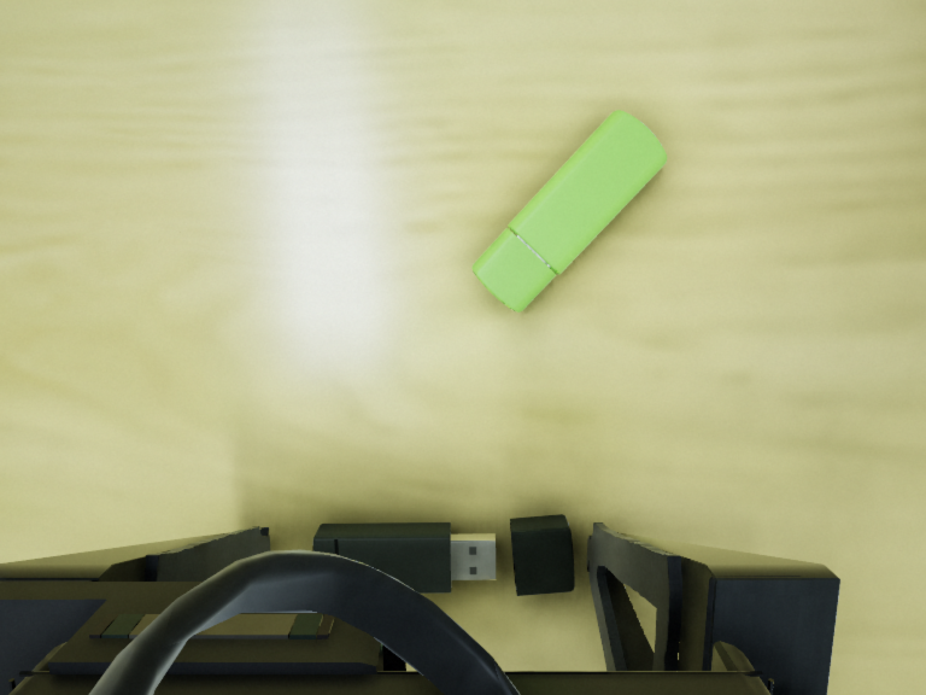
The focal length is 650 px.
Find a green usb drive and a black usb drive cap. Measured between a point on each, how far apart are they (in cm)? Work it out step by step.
Green usb drive: at (566, 216), depth ≈ 16.2 cm
Black usb drive cap: at (550, 535), depth ≈ 17.6 cm
Gap in the image plane ≈ 8.4 cm
Depth gap = 17.6 - 16.2 = 1.4 cm
Straight-line distance = sqrt(gap in the image plane^2 + depth gap^2) = sqrt(8.4^2 + 1.4^2) = 8.5 cm
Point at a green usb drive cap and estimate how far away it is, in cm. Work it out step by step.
Position in the image: (514, 269)
Opposite edges: (487, 249), (536, 295)
Apparent size = sqrt((536 - 487)^2 + (295 - 249)^2) = 67 px
Real size ≈ 1.7 cm
Depth = focal length * real size / apparent size = 650 * 1.7 / 67 = 16.5 cm
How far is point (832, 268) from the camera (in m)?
0.174
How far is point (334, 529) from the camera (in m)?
0.182
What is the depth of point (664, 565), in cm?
12.1
